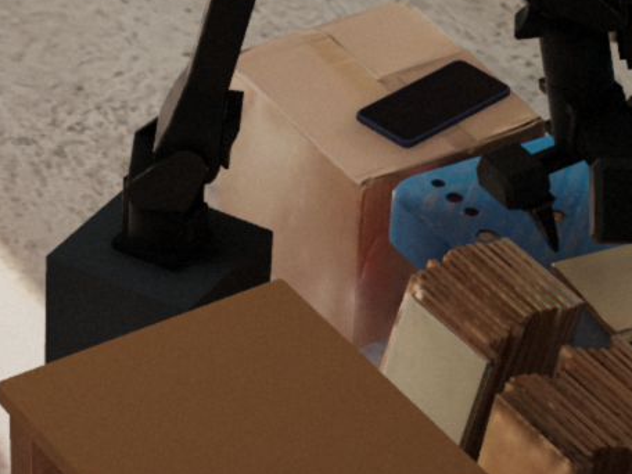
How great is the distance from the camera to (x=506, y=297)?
3322mm

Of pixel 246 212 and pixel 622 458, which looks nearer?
pixel 622 458

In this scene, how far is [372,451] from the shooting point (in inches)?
119.57

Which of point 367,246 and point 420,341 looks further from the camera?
point 367,246

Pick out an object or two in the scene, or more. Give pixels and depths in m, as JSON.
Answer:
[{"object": "brown wooden strip", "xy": [498, 269], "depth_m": 3.354}]

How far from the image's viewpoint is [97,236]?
3.46 m

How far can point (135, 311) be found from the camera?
3.41 meters

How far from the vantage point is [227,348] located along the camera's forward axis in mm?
3133

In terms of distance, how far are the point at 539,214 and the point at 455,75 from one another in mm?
348

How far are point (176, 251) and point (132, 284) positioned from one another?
0.05 meters

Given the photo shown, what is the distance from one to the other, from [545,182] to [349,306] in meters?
0.36

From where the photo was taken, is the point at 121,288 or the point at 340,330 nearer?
the point at 121,288

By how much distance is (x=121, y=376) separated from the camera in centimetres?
310.2

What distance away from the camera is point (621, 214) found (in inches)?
116.08

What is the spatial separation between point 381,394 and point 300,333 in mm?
97

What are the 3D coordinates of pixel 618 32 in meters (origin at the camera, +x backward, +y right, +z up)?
(-3.295, 0.245, 0.166)

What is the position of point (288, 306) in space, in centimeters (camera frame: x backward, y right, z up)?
(-317.8, -2.1, -5.5)

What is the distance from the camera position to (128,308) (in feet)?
11.19
